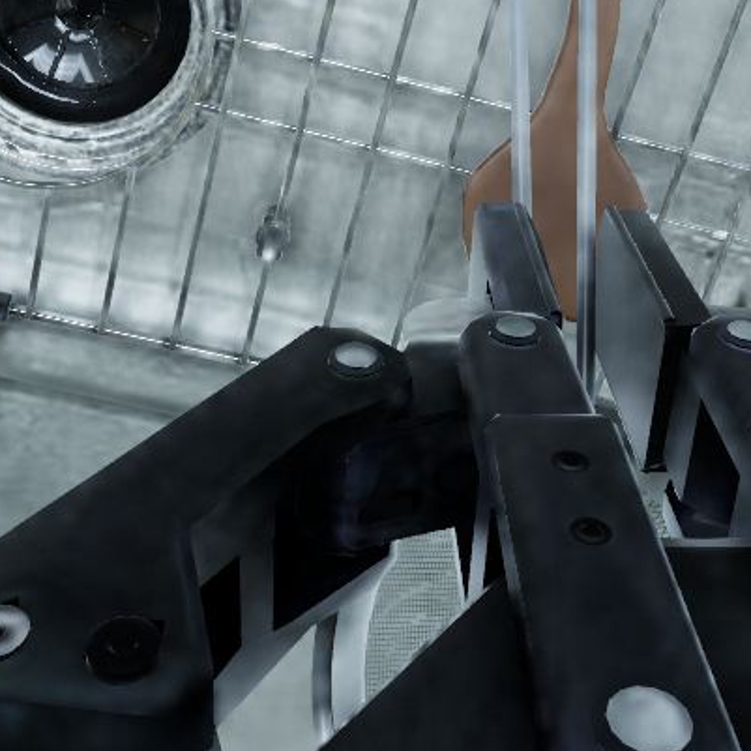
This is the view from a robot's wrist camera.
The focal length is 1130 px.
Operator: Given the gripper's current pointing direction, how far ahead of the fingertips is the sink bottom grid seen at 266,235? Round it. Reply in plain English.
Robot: 22 cm more.
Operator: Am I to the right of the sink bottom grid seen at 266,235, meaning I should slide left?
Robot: yes
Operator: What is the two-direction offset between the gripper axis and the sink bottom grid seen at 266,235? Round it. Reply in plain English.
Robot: It's 6 cm to the left and 9 cm down.
